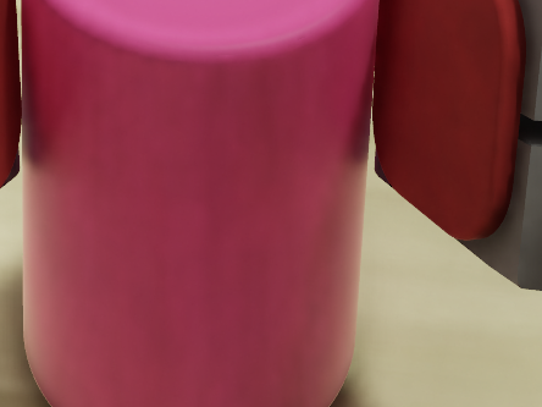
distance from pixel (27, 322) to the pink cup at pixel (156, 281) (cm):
4.4
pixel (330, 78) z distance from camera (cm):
12.3
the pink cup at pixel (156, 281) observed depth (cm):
13.9
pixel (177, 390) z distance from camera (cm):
15.7
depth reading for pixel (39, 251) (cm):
15.2
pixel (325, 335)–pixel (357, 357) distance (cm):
2.9
